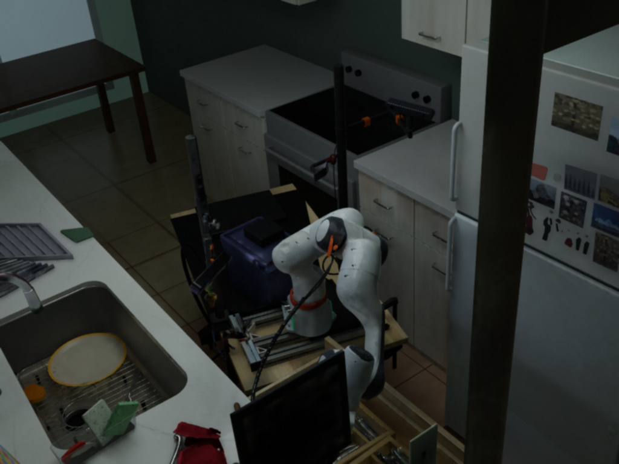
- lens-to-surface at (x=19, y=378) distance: 2.58 metres
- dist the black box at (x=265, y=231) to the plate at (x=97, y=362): 0.76 metres
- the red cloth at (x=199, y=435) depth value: 1.94 metres
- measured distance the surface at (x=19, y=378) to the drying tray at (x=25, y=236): 0.63 metres
